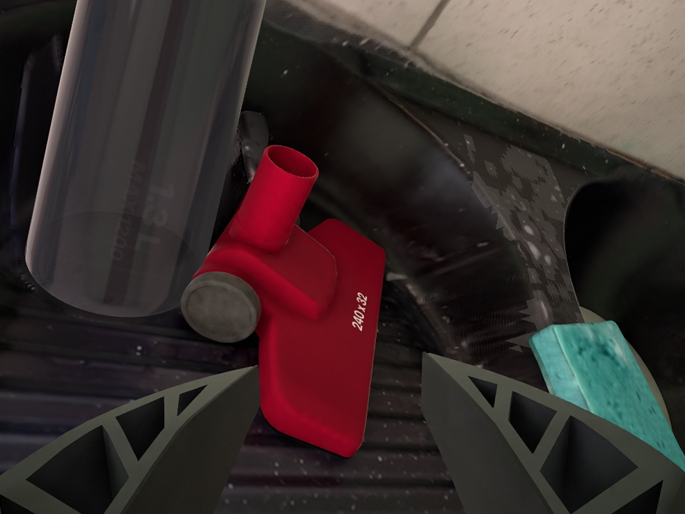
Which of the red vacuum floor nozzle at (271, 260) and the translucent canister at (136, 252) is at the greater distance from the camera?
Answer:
the red vacuum floor nozzle
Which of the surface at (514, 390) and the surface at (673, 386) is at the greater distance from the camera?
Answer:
the surface at (673, 386)
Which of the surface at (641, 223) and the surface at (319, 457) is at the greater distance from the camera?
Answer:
the surface at (641, 223)
